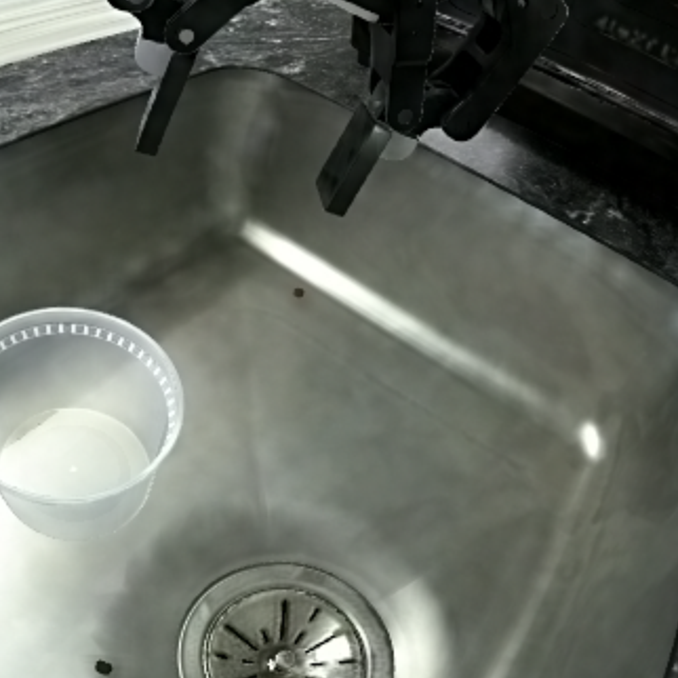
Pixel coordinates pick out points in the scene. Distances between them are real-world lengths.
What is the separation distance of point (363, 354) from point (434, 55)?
0.739 feet

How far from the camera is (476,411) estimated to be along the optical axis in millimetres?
448

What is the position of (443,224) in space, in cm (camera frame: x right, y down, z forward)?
(7.2, -7.8, 43.1)

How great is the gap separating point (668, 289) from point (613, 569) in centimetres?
17.7

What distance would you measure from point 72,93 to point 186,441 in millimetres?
225

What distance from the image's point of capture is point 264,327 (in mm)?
457

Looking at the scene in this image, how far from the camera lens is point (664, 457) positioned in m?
0.333

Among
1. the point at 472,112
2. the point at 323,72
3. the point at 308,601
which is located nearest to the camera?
the point at 472,112

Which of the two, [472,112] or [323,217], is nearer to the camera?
[472,112]

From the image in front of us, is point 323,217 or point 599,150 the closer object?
point 599,150

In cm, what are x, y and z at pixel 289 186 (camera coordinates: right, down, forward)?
(-3.9, -11.8, 48.3)

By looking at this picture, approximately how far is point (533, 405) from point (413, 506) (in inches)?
5.13

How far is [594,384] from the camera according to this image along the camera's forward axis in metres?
0.433

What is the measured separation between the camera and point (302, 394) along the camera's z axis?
0.426m

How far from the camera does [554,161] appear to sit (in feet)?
1.440

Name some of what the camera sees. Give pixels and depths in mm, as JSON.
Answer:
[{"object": "sink drain strainer", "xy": [268, 649], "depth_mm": 331}, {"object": "clear plastic tub", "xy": [9, 380], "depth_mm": 323}]

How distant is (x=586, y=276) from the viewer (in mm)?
395

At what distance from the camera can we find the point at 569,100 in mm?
491
